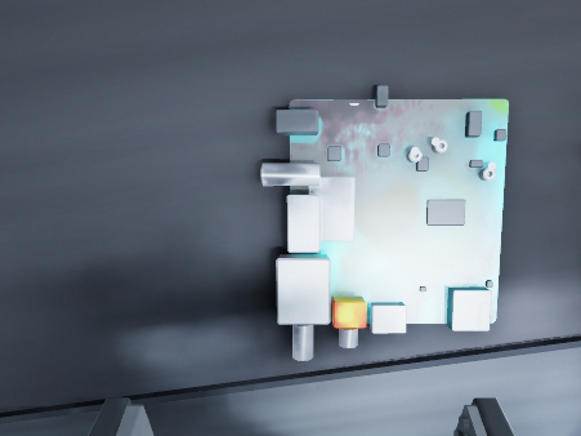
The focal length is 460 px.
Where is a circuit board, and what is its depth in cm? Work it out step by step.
Pixel: (412, 191)
Opposite edges: (378, 85), (405, 328)
Apparent size = sqrt((405 - 378)^2 + (328 - 85)^2) = 244 px
True size: about 9.9 cm
Distance = focal length * true size / apparent size = 460 * 9.9 / 244 = 18.7 cm
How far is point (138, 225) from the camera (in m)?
0.194
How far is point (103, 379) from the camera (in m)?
0.204
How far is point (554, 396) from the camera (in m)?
0.198
